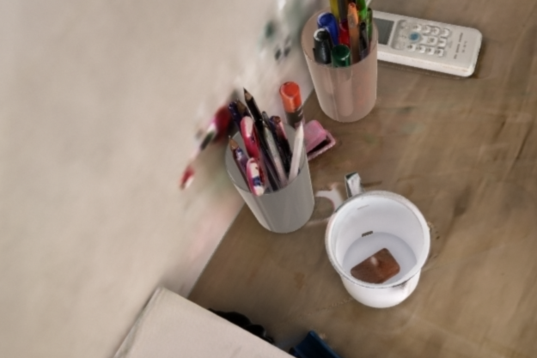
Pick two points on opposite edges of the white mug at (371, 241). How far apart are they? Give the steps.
Actual size ≈ 8.6 cm
Edge pixels: (327, 226), (425, 260)
Size in the image = √((425 − 327)² + (260 − 226)²) = 104 px
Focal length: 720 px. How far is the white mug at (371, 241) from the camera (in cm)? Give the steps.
Depth = focal length × actual size ÷ size in the image = 720 × 8.6 ÷ 104 = 59.5 cm
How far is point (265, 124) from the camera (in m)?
0.610
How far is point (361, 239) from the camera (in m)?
0.695
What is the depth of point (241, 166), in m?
0.596
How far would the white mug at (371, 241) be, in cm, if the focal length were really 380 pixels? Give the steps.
Depth = focal length × actual size ÷ size in the image = 380 × 8.6 ÷ 104 = 31.4 cm
